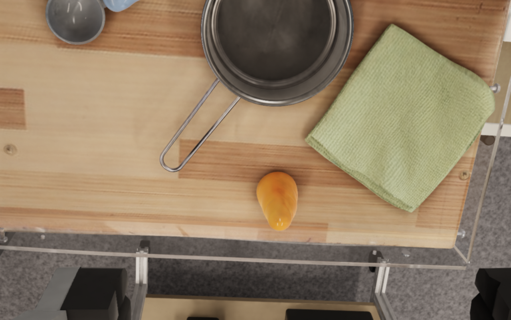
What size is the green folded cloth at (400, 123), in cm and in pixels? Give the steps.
Actual span ~ 10.7 cm
Opposite edges: (359, 181), (448, 59)
Apparent span = sqrt((448 - 359)**2 + (181 - 59)**2) = 151 px
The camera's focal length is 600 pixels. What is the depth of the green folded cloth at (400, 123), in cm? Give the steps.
Distance = focal length * actual span / apparent span = 600 * 10.7 / 151 = 42.5 cm
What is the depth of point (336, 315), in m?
1.091
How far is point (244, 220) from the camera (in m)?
0.458
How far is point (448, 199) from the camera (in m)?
0.462
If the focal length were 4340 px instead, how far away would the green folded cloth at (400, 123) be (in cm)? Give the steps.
Distance = focal length * actual span / apparent span = 4340 * 10.7 / 151 = 307.5 cm
